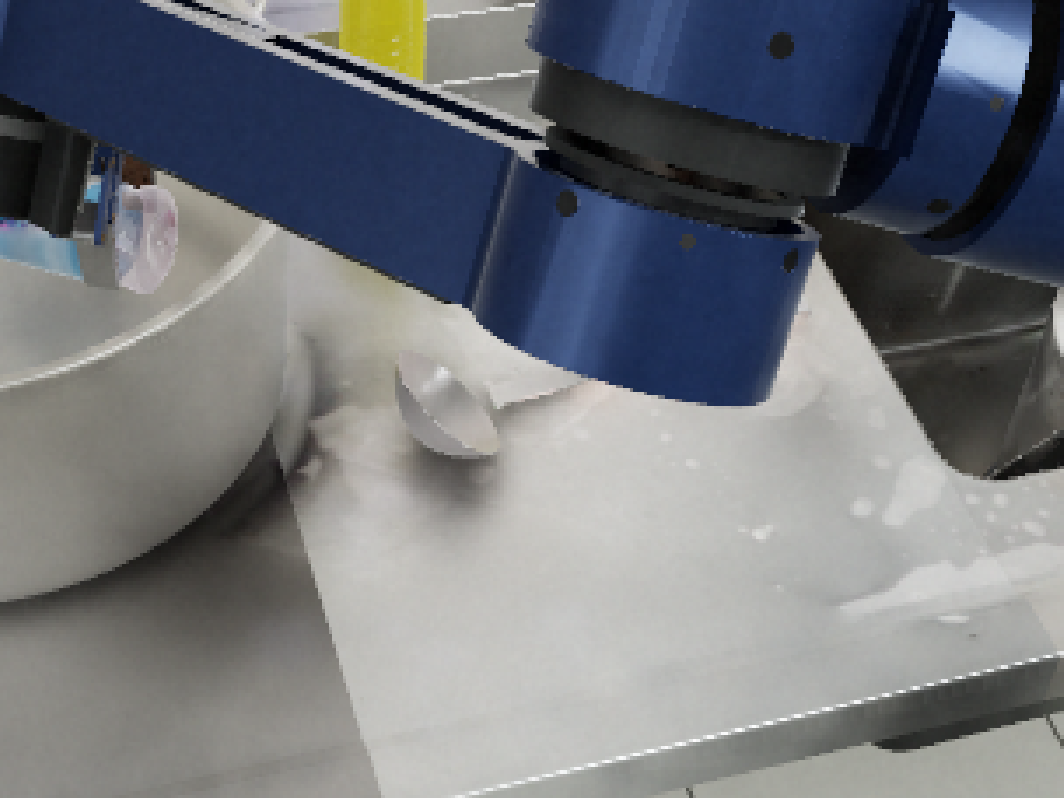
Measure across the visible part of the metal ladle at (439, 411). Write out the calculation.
Actual span ≈ 7.5 cm
Edges: (395, 367), (482, 454)
Span in the image = sqrt((482 - 395)^2 + (454 - 367)^2) = 123 px
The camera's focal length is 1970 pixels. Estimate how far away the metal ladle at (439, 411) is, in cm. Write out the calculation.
Distance = focal length * actual span / span in the image = 1970 * 7.5 / 123 = 120.1 cm
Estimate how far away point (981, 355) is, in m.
1.743
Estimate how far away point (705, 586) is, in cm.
115.1
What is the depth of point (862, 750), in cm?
217.5
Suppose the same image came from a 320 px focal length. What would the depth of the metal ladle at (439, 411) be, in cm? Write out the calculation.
Distance = focal length * actual span / span in the image = 320 * 7.5 / 123 = 19.5 cm
